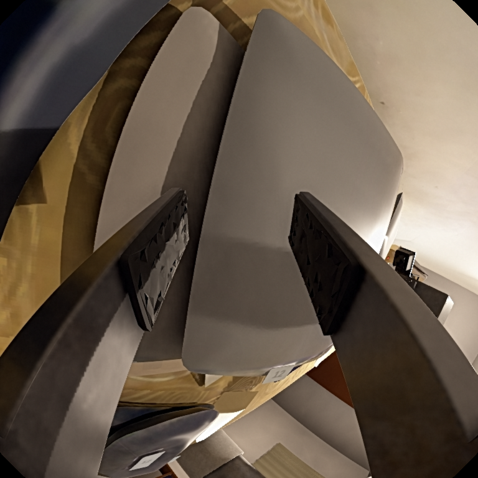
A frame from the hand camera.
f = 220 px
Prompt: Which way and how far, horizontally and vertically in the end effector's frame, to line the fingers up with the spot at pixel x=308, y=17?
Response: right by 66 mm and up by 165 mm

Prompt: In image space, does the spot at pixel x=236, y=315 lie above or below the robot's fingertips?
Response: below

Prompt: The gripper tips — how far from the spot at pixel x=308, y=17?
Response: about 220 mm

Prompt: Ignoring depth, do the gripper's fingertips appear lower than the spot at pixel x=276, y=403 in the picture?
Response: no

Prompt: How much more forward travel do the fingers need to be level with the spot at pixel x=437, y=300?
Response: about 46 mm

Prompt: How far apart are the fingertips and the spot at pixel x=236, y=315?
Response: about 74 mm

